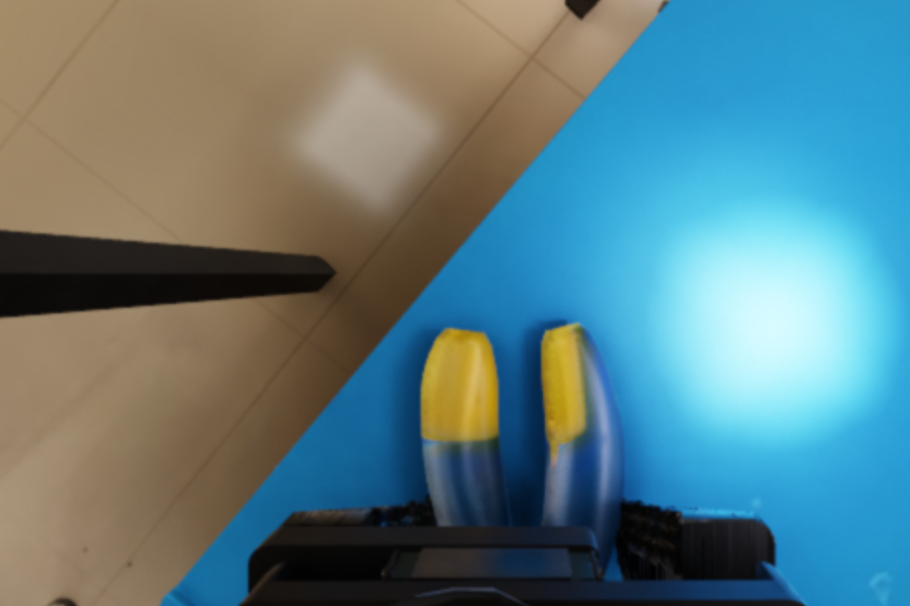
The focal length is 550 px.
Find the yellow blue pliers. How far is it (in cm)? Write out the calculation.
Position in the image: (597, 430)
Edges: (547, 449), (624, 449)
Size in pixels = 624 - 547 = 77 px
Physical size ≈ 2.5 cm
Depth = focal length * physical size / size in pixels = 550 * 2.5 / 77 = 17.9 cm
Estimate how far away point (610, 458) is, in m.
0.179
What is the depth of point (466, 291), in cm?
19.7
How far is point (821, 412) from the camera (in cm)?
19.6
